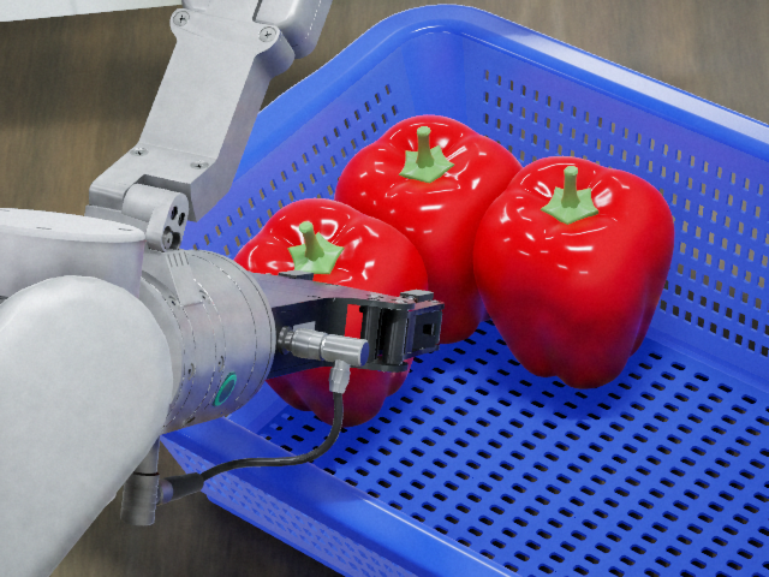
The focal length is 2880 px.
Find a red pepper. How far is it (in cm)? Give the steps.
Position in the image: (564, 238)
Edge pixels: (532, 373), (601, 166)
Size in pixels = sqrt((601 - 532)**2 + (373 - 166)**2) = 218 px
Real size ~ 9.5 cm
Depth = focal length * real size / size in pixels = 2880 * 9.5 / 218 = 125.5 cm
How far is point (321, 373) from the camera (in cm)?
117.3
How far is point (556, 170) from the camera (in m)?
1.20
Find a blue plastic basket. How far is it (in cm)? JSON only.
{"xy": [294, 511], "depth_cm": 114.3}
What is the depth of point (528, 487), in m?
1.19
